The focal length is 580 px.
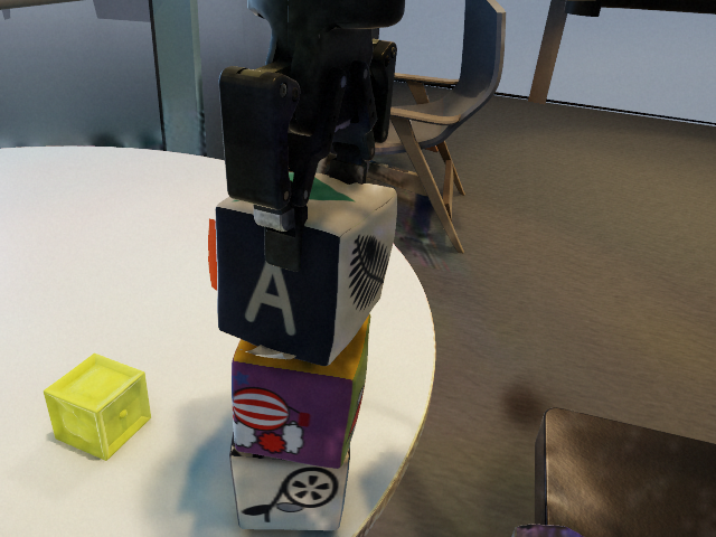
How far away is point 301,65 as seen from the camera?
0.823ft

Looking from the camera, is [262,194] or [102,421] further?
[102,421]

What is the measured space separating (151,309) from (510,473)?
1094 millimetres

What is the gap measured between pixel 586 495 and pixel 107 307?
512 mm

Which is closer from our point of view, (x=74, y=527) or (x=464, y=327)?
(x=74, y=527)

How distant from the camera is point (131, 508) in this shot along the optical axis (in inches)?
16.77

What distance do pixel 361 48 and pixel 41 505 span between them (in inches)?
15.35

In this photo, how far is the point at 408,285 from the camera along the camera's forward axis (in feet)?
2.41

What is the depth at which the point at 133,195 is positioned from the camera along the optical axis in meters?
0.90

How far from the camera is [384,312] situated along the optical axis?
0.68 meters

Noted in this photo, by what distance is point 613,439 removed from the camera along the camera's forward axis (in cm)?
49.3

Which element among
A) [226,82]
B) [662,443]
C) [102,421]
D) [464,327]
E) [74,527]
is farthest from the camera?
[464,327]

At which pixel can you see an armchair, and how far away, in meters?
(406, 132), 2.231 meters

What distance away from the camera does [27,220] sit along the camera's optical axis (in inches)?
31.53

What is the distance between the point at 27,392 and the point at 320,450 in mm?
317

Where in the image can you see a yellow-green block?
[102,404]

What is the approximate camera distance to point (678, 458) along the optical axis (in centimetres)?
47.9

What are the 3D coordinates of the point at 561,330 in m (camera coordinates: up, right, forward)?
(-0.214, 0.701, 1.992)

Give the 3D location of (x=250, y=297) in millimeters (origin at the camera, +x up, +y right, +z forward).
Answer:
(-16, -59, 317)
